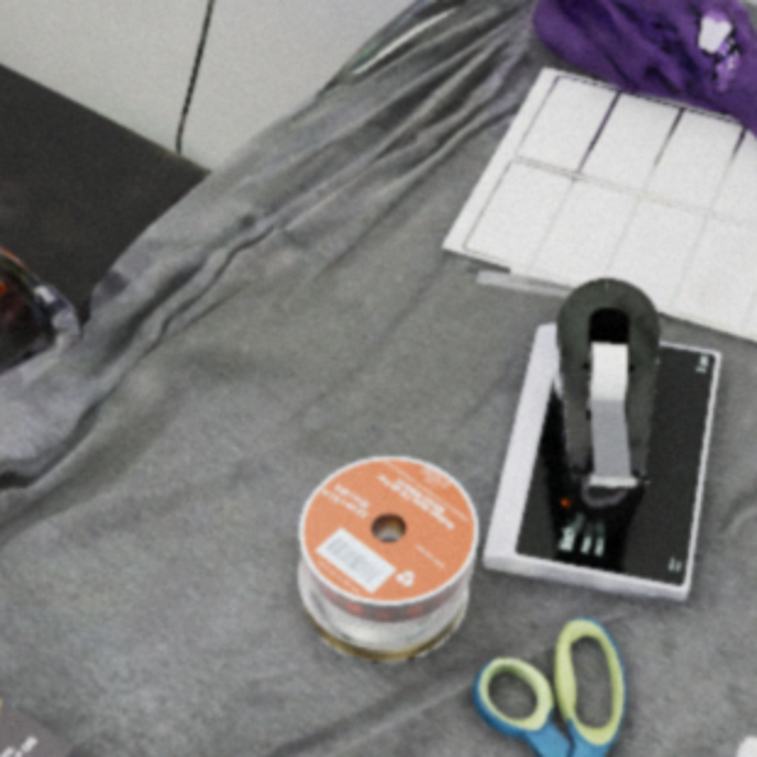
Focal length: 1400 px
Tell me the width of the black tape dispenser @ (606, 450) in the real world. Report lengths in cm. The black tape dispenser @ (606, 450): about 5.6 cm.
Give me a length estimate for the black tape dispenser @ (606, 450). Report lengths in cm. Approximately 16.4 cm.
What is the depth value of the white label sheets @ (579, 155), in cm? It's about 104.2 cm away.
